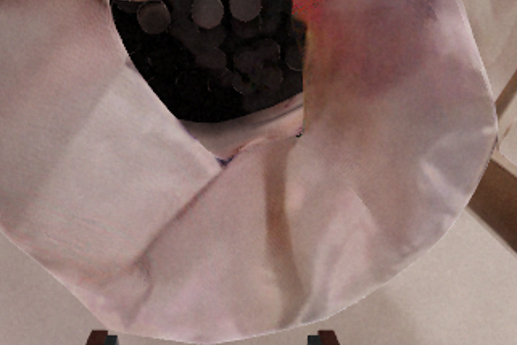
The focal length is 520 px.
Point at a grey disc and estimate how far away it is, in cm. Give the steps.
Pixel: (147, 13)
Edge pixels: (137, 16), (170, 16)
Apparent span = 170 - 137 = 33 px
Actual span ≈ 3.4 cm
Distance = focal length · actual span / apparent span = 520 · 3.4 / 33 = 53.6 cm
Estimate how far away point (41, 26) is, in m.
0.308
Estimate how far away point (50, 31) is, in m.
0.316
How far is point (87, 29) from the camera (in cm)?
34.5
